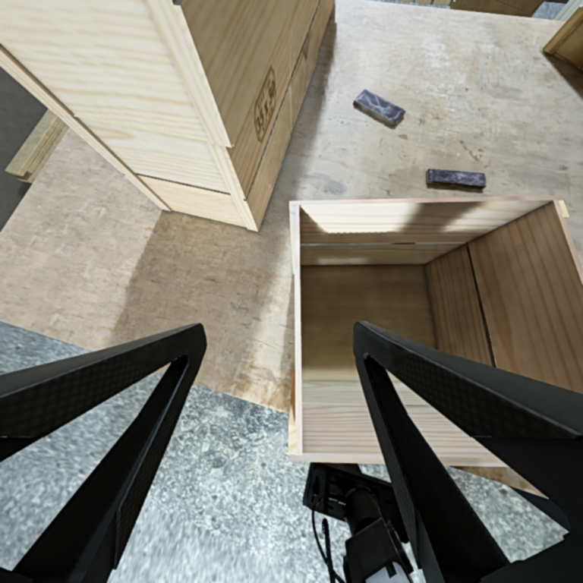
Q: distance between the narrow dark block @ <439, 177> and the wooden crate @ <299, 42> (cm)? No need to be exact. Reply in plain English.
distance from the narrow dark block @ <439, 177> to the wooden crate @ <299, 42> is roughly 50 cm

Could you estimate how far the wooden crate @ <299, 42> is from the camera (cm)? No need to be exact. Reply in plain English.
Seen from the camera, the wooden crate @ <299, 42> lies at a depth of 42 cm.

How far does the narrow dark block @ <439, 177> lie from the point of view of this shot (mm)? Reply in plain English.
The estimated depth of the narrow dark block @ <439, 177> from the camera is 481 mm.

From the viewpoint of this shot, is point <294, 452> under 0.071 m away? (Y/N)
N

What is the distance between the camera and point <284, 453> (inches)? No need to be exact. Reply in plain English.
From where the picture was taken, point <284, 453> is about 41 in away.

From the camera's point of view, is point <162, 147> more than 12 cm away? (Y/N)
Y

